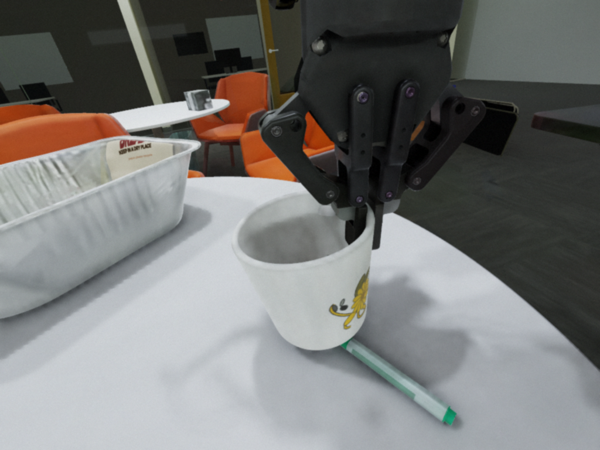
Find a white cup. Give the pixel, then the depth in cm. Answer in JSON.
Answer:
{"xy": [320, 263], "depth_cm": 14.5}

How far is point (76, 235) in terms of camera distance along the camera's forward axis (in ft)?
0.94

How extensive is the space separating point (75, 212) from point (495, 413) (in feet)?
1.25

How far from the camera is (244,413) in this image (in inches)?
7.21

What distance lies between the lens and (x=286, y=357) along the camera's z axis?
8.41 inches

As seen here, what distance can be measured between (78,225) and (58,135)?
109.5 cm

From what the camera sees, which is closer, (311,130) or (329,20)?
(329,20)

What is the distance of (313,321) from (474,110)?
0.15m

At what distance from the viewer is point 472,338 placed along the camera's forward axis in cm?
21.2

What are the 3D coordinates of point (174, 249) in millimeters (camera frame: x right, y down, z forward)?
(-160, 32, 354)

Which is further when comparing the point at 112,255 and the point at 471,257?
the point at 471,257

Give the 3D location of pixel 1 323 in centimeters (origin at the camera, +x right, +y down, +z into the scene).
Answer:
(-29.3, 9.7, 27.4)

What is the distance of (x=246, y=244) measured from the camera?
0.20 metres

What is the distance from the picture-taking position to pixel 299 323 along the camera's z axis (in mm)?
178

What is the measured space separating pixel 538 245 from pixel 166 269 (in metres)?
1.72

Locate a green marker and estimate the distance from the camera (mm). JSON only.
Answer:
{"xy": [423, 399], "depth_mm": 171}

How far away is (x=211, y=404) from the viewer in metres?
0.19

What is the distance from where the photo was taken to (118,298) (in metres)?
0.29

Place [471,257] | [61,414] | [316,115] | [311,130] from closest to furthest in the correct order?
1. [316,115]
2. [61,414]
3. [471,257]
4. [311,130]
